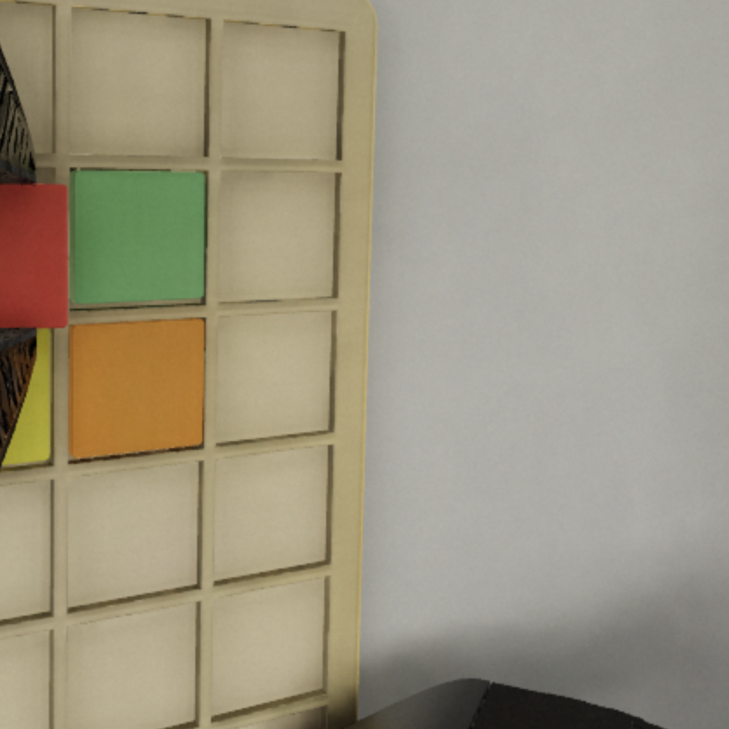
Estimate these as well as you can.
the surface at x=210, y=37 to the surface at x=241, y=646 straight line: 0.13m
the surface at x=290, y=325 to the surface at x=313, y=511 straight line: 0.04m
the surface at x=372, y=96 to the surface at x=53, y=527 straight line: 0.11m
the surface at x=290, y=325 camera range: 0.24m
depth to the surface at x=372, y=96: 0.23m
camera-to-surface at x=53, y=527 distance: 0.22m
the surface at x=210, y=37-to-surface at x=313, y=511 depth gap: 0.03m
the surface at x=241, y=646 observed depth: 0.25m
